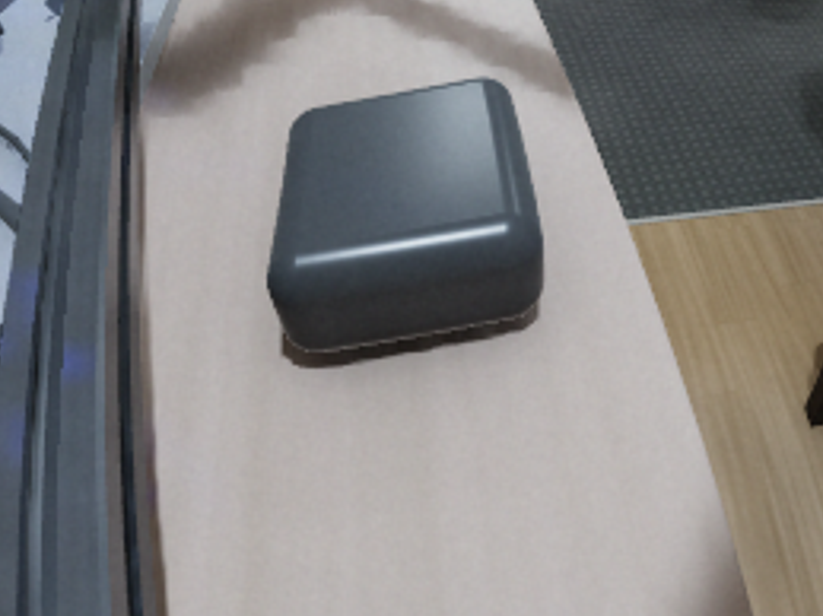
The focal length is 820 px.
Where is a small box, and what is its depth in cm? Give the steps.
Pixel: (411, 217)
Opposite edges: (273, 238), (533, 191)
Size in the image = √((533 − 273)² + (238 − 191)²) = 264 px
True size ≈ 5.8 cm
Depth = focal length × true size / size in the image = 820 × 5.8 / 264 = 18.0 cm
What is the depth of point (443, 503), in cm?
15.7
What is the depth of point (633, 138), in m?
1.513
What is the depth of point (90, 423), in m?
0.141
